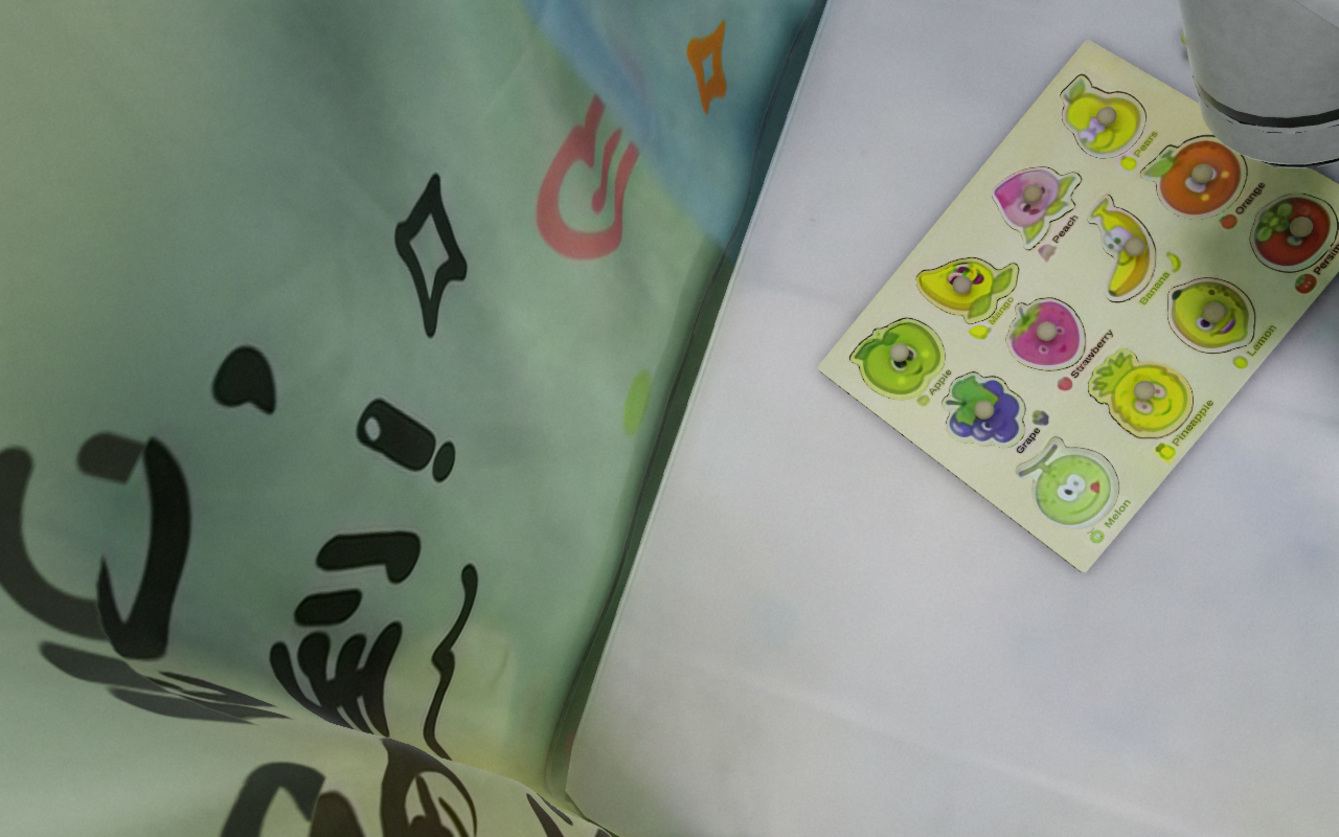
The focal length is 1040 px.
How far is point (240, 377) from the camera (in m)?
0.370
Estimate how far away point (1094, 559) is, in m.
0.673
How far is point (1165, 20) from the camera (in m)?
0.729
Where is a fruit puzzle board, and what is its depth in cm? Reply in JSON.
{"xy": [1034, 482], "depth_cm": 69.5}
